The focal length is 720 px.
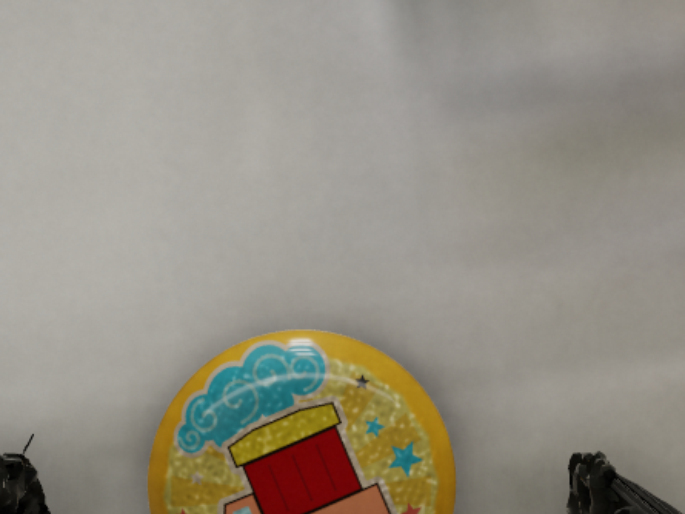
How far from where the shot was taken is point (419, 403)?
0.099m

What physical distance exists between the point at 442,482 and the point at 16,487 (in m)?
0.054

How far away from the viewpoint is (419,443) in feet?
0.320

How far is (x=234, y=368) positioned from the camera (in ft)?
0.322

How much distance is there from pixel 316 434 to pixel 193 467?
1.7cm

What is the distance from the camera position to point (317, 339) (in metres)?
0.099

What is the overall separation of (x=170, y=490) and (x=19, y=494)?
1.9 centimetres

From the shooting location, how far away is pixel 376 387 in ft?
0.320

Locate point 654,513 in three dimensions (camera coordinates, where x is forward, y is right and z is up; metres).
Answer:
(0.075, 0.032, -0.027)

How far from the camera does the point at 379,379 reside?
0.322 feet

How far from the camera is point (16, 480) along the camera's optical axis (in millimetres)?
86

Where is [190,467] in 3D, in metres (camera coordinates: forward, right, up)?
(0.097, -0.020, -0.028)

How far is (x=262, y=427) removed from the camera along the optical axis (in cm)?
9.6

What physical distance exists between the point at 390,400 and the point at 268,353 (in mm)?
18

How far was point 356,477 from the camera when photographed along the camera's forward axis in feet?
0.316

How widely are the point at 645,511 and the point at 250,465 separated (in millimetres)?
49

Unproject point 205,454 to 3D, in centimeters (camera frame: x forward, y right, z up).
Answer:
(9.7, -1.8, -2.7)
